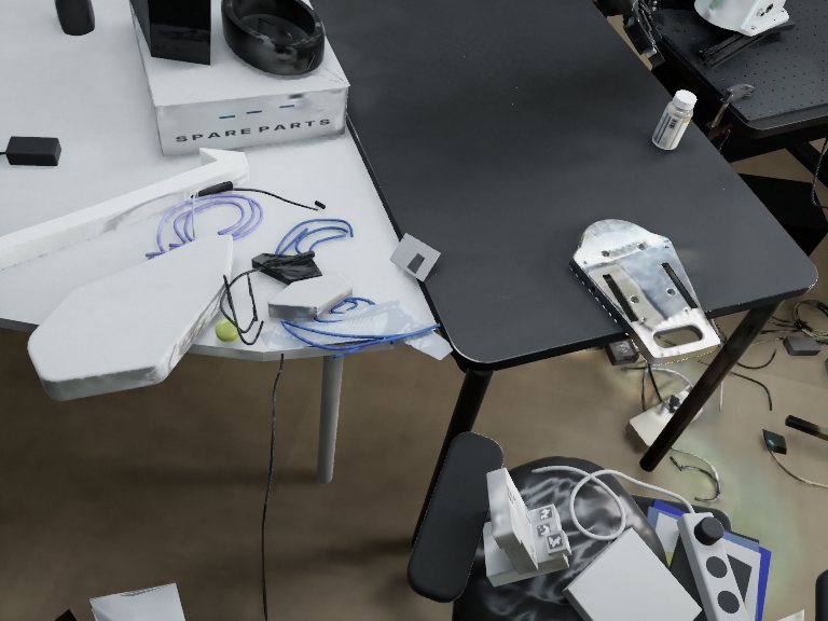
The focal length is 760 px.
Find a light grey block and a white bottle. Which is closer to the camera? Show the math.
Light grey block: at (301, 304), depth: about 112.0 cm
White bottle: at (680, 121), depth: about 141.7 cm
Compare the depths: 112.0 < 141.7
Closer to the camera: light grey block
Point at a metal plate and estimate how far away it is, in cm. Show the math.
Position in the image: (657, 287)
Edges: (594, 223), (701, 354)
Size in pixels = sqrt((701 - 594)^2 + (354 - 223)^2) = 169 px
Actual size: about 28.5 cm
Distance from the camera = focal length * actual size / size in pixels = 760 * 28.5 / 169 = 128.2 cm
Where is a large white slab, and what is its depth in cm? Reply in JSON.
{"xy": [85, 354], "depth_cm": 100.2}
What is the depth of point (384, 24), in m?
1.618
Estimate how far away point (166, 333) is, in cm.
104.3
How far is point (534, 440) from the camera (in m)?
1.889
